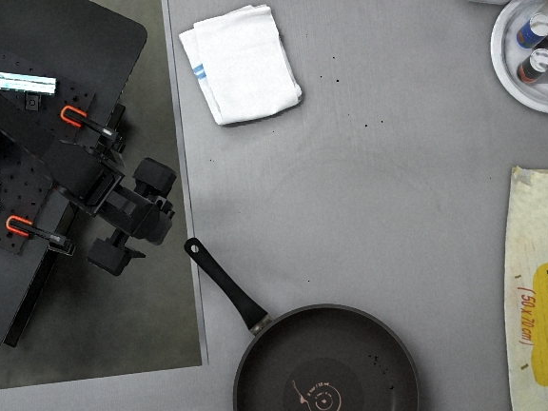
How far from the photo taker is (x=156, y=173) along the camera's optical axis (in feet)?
7.059

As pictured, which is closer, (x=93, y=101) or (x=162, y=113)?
(x=93, y=101)

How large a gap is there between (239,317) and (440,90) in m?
0.531

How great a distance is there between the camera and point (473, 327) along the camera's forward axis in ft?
7.896

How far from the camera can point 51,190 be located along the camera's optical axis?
233.7 cm

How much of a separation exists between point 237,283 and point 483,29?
62.8cm

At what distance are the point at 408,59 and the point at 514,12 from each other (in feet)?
0.670

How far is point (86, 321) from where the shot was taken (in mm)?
3264

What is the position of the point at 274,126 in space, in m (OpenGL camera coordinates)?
(0.001, 0.137, -2.422)

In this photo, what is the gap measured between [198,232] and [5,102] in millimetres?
550

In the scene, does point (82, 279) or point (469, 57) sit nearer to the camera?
point (469, 57)

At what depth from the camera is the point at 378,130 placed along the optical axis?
2437mm

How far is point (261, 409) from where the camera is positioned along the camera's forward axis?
2.351m

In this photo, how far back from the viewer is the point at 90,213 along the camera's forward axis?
6.612 ft

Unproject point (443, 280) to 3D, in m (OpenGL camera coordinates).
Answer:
(0.292, -0.128, -2.413)

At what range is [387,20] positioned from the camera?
2.465 m
